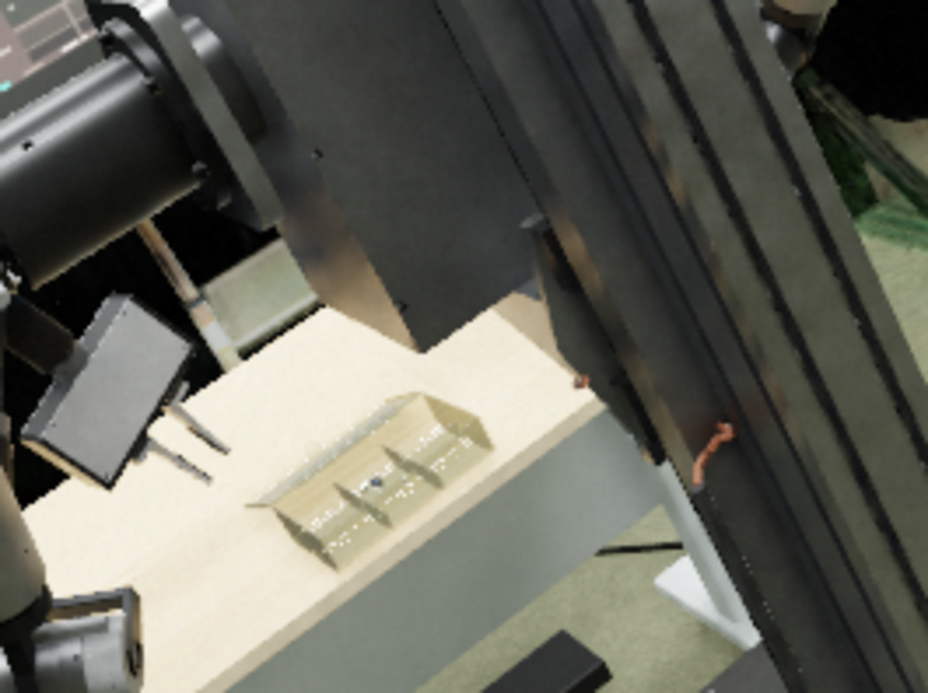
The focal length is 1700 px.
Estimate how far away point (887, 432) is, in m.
0.910
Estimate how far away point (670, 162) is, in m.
0.839
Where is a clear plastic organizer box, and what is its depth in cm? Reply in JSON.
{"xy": [313, 491], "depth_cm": 157.7}
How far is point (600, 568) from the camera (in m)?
2.434
